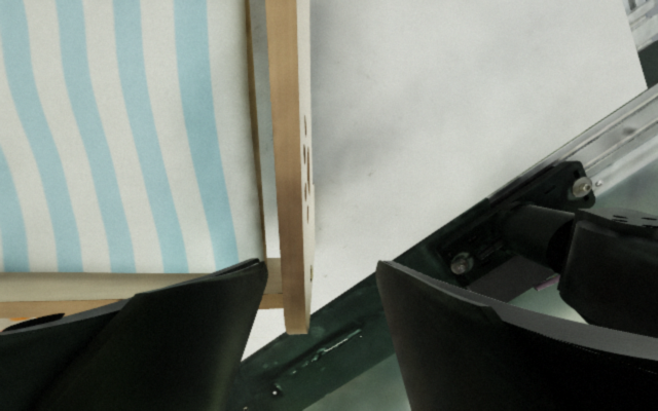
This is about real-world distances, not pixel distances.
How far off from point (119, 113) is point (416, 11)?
28.4 centimetres

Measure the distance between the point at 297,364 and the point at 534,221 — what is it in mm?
361

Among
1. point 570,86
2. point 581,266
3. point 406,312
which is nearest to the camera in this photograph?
point 406,312

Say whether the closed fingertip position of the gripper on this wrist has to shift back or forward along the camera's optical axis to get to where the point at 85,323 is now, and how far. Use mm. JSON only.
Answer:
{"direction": "back", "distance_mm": 69}

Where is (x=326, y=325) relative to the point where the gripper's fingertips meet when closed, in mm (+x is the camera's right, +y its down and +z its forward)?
(1, 148, 178)

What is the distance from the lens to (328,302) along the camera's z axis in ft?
0.909

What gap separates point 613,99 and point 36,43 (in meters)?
0.542

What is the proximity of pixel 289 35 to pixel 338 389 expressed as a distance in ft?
1.428

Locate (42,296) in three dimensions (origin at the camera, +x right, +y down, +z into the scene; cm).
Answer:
(-18.3, 5.8, 12.2)

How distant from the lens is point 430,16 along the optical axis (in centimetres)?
20.7

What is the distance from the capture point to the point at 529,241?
0.657ft

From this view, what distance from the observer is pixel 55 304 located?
0.388 feet

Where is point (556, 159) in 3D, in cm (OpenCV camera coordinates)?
(30.4, -6.1, 25.4)

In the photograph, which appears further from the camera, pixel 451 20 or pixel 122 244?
pixel 451 20

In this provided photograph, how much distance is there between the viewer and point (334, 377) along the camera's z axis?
0.989 feet

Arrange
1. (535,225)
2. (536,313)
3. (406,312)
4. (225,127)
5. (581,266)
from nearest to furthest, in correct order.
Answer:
(536,313), (406,312), (225,127), (581,266), (535,225)

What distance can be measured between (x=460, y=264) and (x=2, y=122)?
16.58 inches

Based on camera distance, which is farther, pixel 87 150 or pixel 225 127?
pixel 87 150

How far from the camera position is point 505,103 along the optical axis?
23.0 cm

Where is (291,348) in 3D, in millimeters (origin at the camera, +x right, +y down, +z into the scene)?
(-56, 215, 286)

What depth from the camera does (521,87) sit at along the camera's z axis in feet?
0.746

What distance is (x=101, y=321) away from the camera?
3.5 centimetres

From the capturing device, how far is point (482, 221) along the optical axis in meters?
0.239

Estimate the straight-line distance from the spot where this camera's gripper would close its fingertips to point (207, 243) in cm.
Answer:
8.6

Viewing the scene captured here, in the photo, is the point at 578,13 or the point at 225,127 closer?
the point at 225,127

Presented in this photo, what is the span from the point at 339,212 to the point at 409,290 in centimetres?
18.2

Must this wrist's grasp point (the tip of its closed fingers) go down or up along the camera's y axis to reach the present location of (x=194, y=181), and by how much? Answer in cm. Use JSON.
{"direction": "up", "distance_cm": 4.2}
